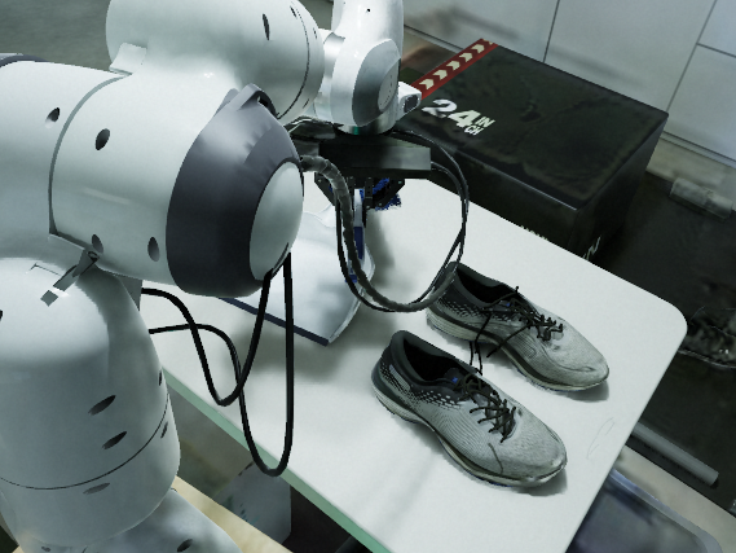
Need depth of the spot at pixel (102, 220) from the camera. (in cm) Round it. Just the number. 32
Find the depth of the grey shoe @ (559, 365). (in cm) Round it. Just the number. 88
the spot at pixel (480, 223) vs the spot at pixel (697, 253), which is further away spot at pixel (697, 253)
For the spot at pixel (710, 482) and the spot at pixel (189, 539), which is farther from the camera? spot at pixel (710, 482)
